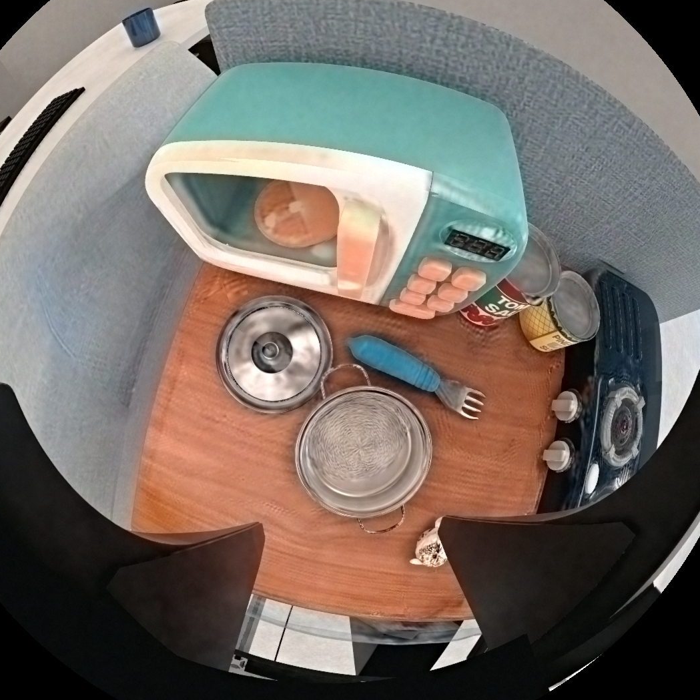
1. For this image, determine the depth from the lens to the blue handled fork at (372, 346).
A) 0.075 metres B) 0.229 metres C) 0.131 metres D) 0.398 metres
B
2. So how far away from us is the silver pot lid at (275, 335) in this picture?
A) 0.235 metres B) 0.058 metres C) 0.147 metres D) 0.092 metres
A
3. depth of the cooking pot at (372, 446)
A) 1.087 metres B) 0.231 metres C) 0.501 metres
B
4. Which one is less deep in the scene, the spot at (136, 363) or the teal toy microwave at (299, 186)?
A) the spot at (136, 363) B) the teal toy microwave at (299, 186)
B
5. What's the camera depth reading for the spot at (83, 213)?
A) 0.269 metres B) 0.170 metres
B
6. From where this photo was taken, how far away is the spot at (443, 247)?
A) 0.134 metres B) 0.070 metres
A
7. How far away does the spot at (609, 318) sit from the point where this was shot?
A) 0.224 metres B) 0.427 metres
A
